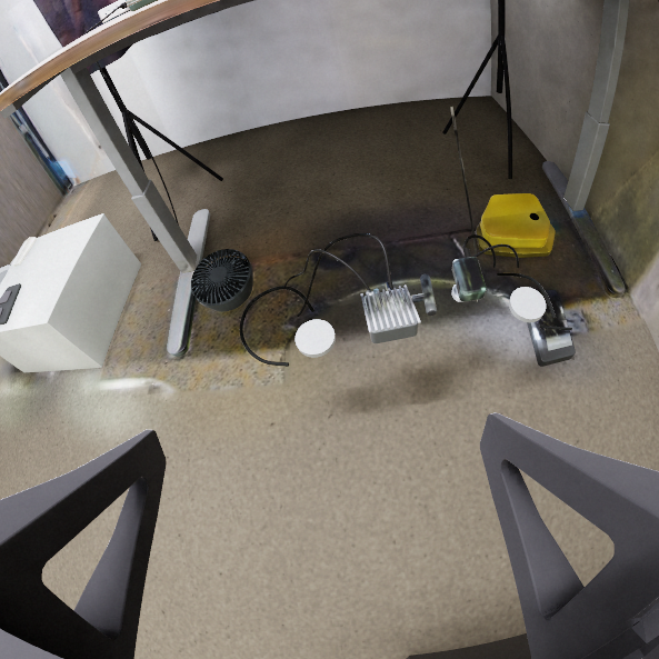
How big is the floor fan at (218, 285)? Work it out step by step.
Actual span ~ 20.0 cm
Endpoints: (201, 303), (246, 258)
Apparent span = sqrt((246 - 201)**2 + (303 - 258)**2) = 64 px
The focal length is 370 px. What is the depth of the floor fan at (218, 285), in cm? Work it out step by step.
Depth = focal length * actual span / apparent span = 370 * 20.0 / 64 = 115.6 cm
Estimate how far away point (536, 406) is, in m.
0.766
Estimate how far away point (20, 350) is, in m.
1.046
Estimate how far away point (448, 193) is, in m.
1.260
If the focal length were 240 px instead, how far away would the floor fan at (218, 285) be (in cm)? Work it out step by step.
Depth = focal length * actual span / apparent span = 240 * 20.0 / 64 = 75.0 cm
